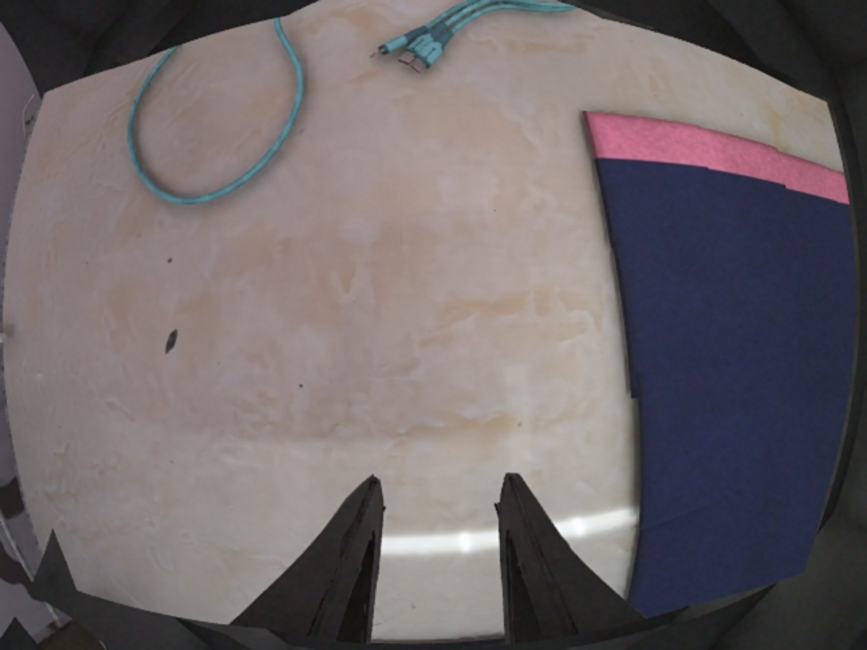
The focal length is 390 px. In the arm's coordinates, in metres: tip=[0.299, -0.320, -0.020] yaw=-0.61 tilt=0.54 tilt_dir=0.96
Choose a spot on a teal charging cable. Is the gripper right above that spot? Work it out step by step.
Teal charging cable: pixel (423, 44)
Spot straight below the gripper: (439, 438)
Error right in the picture ~ -0.006 m
Error up in the picture ~ 0.191 m
Picture right, in the arm's axes = (cos(yaw), sin(yaw)) = (cos(-0.61), sin(-0.61)) = (0.820, -0.573)
Picture up, in the arm's axes = (-sin(yaw), cos(yaw)) = (0.573, 0.820)
Move = error right * picture right + error up * picture up = -0.006 * (0.820, -0.573) + 0.191 * (0.573, 0.820) = (0.105, 0.160) m
New position = tip + move = (0.299, -0.320) + (0.105, 0.160) = (0.404, -0.160) m
Distance to move = sqrt(0.105**2 + 0.160**2) = 0.191 m
Lined up (within 0.02 m)? 0.191 >= 0.02, so no
